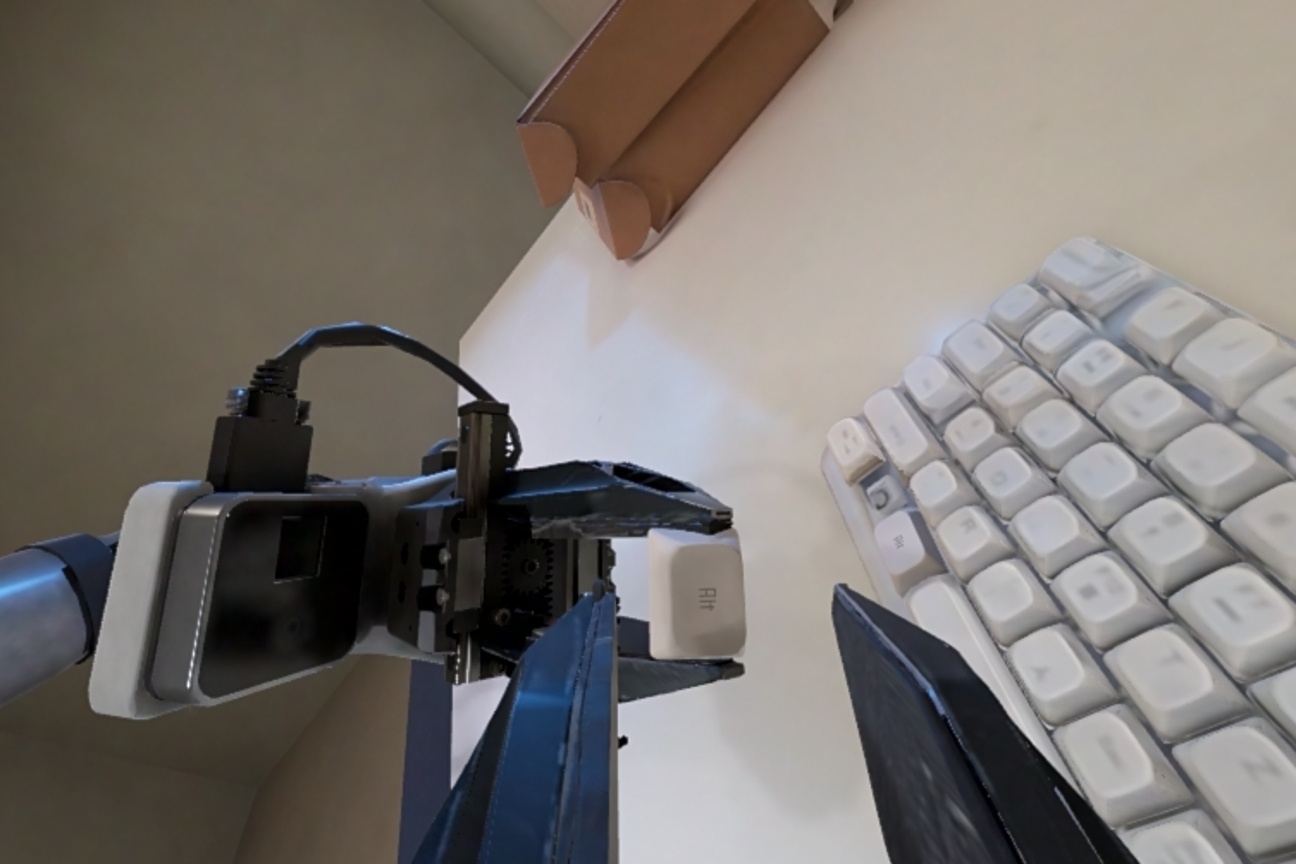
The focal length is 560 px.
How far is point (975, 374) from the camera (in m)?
0.189
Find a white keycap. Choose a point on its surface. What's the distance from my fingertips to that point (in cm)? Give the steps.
Where the fingertips would meet: pixel (719, 603), depth ≈ 9.2 cm
White keycap: pixel (691, 608), depth ≈ 10.0 cm
Forward = object depth − fingertip depth = 10.0 − 9.2 = 0.8 cm
Right of the fingertips ≈ -0.4 cm
Down from the fingertips ≈ 0.5 cm
Total distance = √(forward² + right² + down²) = √(0.8² + (-0.4)² + 0.5²) = 1.0 cm
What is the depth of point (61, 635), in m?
0.255
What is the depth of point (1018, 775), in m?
0.052
